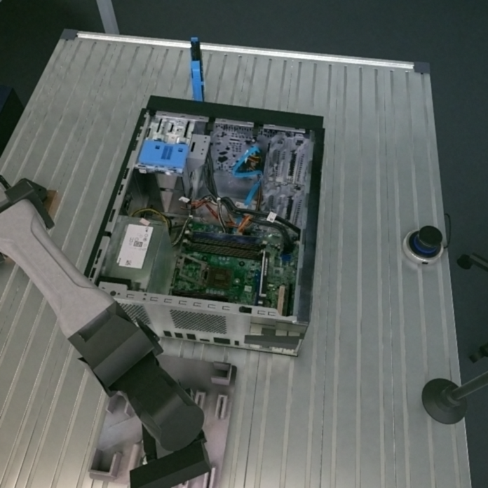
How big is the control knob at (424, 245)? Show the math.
Physical span ~ 7.4 cm
Endpoints: (405, 252), (442, 240)
Span in pixels = sqrt((442 - 405)**2 + (252 - 240)**2) = 39 px
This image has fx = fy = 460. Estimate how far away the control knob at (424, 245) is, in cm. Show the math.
Depth = focal length * physical span / span in pixels = 460 * 7.4 / 39 = 87.3 cm
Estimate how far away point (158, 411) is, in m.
0.491
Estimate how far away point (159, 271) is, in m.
0.805
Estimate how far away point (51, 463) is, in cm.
75.6
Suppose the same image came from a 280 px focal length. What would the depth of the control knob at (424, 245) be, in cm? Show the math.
Depth = focal length * physical span / span in pixels = 280 * 7.4 / 39 = 53.1 cm
